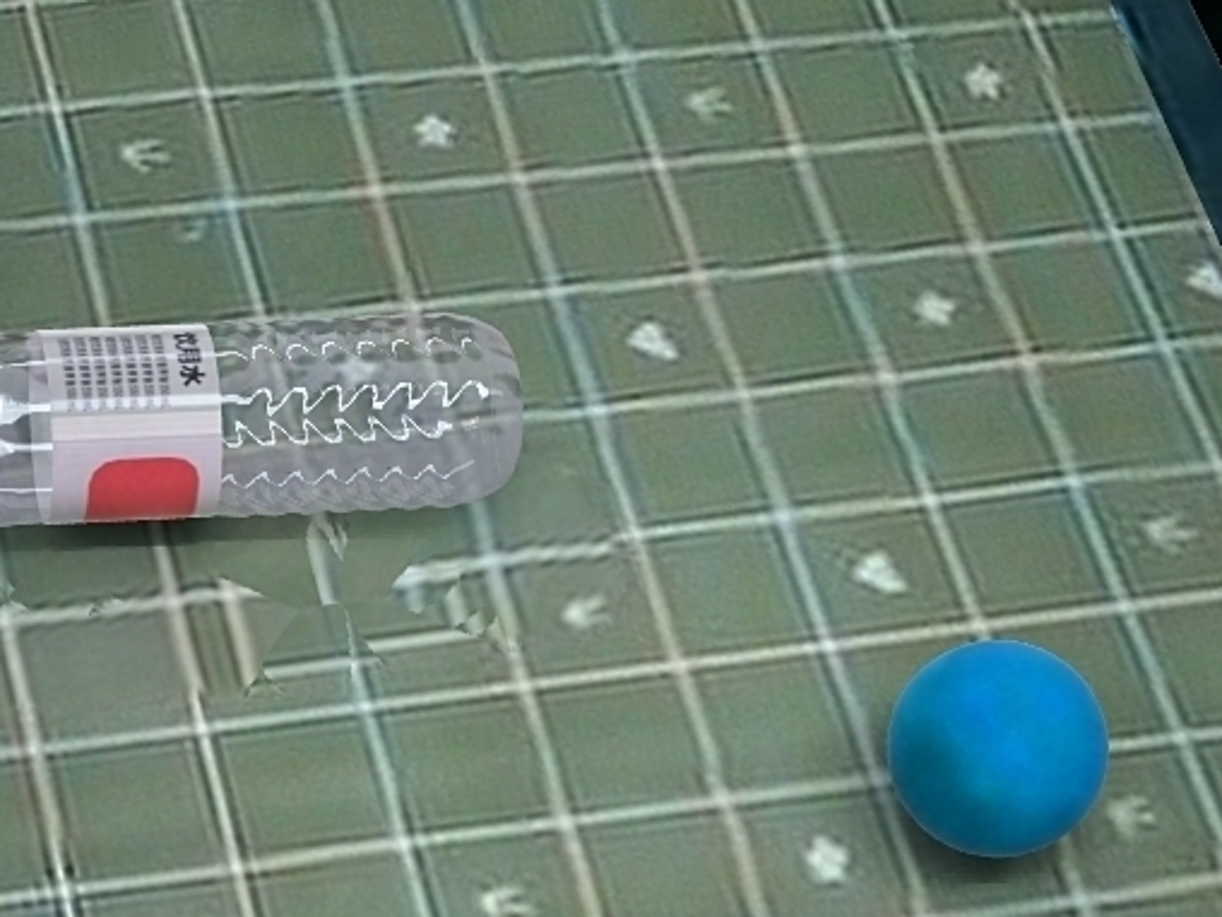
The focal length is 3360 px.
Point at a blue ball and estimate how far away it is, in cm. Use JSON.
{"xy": [1025, 732], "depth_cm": 95.3}
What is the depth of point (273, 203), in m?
1.100
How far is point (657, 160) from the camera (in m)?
1.131
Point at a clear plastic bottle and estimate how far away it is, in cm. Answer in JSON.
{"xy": [208, 395], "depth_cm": 98.5}
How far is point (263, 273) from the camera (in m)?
1.084
